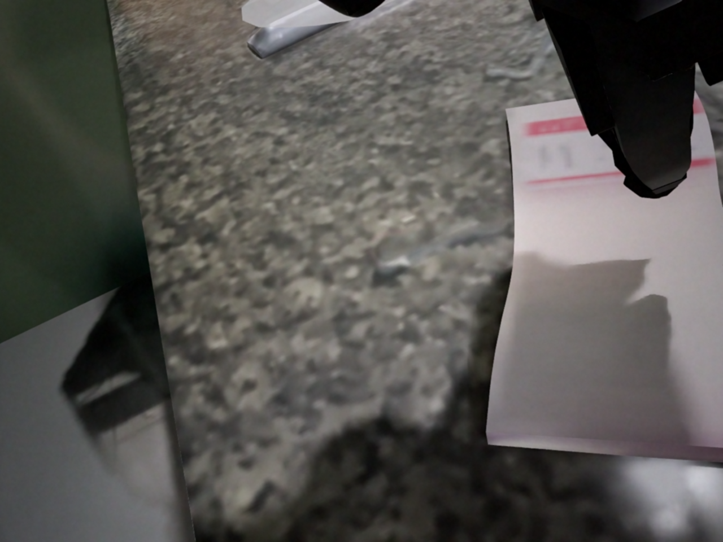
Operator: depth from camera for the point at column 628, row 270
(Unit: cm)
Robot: roughly 26.2 cm
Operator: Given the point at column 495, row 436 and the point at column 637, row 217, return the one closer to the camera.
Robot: the point at column 495, row 436
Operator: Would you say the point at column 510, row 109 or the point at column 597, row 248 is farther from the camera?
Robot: the point at column 510, row 109
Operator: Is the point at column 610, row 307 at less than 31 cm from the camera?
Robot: yes
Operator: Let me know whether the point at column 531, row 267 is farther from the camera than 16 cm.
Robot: yes
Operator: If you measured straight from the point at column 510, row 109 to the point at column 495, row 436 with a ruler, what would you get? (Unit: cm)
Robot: roughly 21.4 cm
